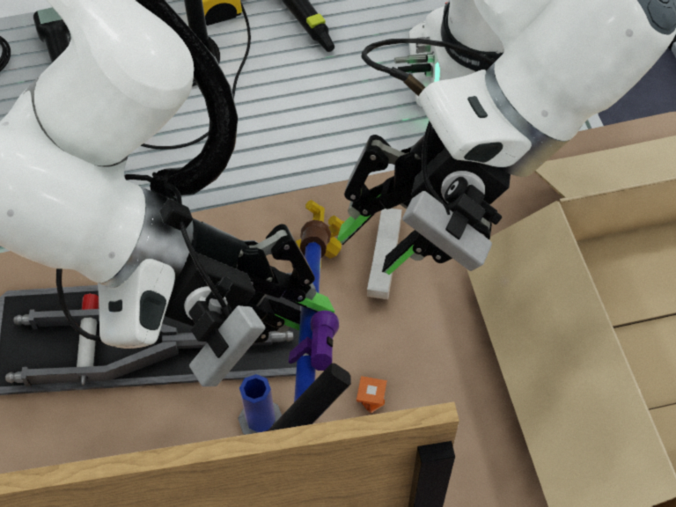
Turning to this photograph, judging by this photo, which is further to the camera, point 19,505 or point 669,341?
point 669,341

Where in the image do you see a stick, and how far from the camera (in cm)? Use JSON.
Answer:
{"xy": [334, 384], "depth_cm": 80.0}

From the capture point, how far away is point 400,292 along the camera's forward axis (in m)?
1.180

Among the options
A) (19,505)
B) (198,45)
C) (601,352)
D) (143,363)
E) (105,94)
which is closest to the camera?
(19,505)

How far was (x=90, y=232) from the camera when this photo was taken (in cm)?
77.6

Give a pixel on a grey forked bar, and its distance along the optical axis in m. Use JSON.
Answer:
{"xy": [33, 376], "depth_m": 1.098}

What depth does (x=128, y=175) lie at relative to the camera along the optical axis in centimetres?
87.1

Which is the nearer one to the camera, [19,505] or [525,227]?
[19,505]

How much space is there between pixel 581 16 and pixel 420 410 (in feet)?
1.119

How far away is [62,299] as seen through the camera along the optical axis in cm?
92.0

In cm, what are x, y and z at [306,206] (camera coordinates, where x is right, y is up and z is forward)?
(-3.7, 5.6, 119.6)

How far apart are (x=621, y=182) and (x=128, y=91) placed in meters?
0.617

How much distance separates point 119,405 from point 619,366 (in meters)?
0.533

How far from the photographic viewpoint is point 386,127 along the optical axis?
4.918ft

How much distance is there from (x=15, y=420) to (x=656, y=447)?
0.669 m

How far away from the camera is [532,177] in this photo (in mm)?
1268

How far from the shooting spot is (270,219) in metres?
1.237

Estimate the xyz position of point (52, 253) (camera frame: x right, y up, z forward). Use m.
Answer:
(-0.220, 0.000, 0.775)

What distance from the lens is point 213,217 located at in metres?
1.239
